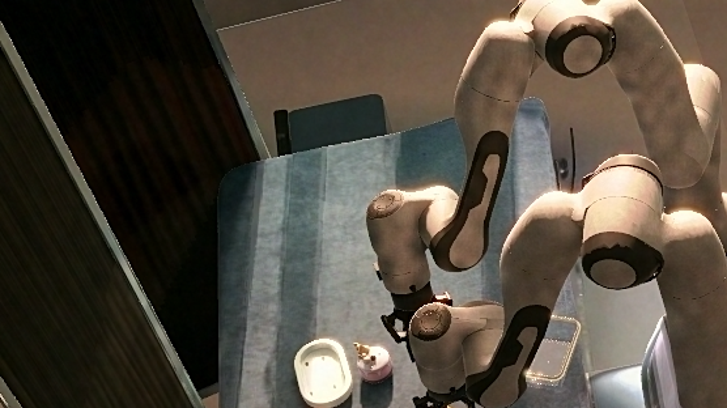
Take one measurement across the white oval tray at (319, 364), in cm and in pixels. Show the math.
Actual size ~ 10.0 cm
Edge pixels: (298, 381), (347, 367)
Size in the image = sqrt((347 - 298)**2 + (381 - 367)**2) = 51 px
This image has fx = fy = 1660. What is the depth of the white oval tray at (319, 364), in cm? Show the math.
Distance = focal length * actual size / size in the image = 1660 * 10.0 / 51 = 325.5 cm
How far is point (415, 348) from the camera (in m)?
2.743
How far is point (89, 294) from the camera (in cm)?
294.8
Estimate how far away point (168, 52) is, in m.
3.368
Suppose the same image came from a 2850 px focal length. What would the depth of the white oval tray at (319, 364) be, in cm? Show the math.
Distance = focal length * actual size / size in the image = 2850 * 10.0 / 51 = 558.8 cm
